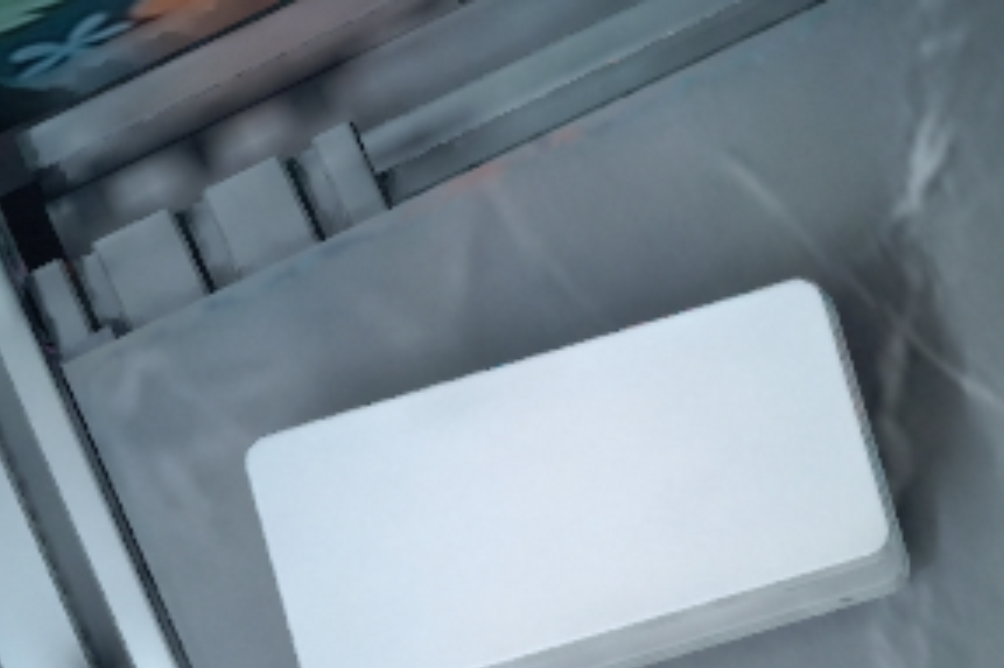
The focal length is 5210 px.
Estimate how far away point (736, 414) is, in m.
1.191
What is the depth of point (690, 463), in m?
1.191
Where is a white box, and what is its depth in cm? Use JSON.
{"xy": [715, 512], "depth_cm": 118.9}
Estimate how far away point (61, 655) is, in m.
1.256
